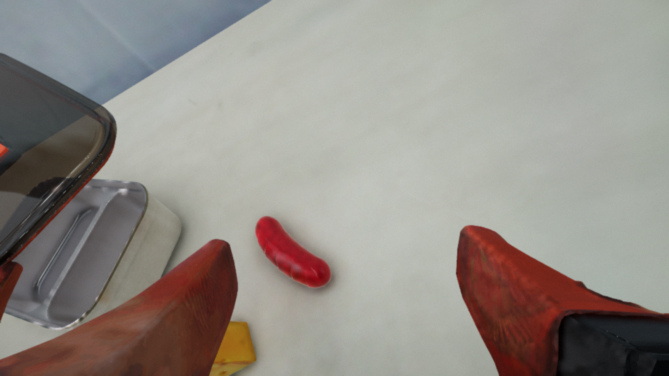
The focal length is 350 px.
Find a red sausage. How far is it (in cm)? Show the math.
Location: (285, 260)
Endpoints: (278, 268), (299, 244)
Apparent span = √((299 - 278)² + (268 - 244)²) = 32 px
Actual span ≈ 2.8 cm
Depth = focal length × actual span / apparent span = 350 × 2.8 / 32 = 30.6 cm
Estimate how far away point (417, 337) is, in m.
0.258
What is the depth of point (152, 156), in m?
0.486
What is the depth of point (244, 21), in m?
0.584
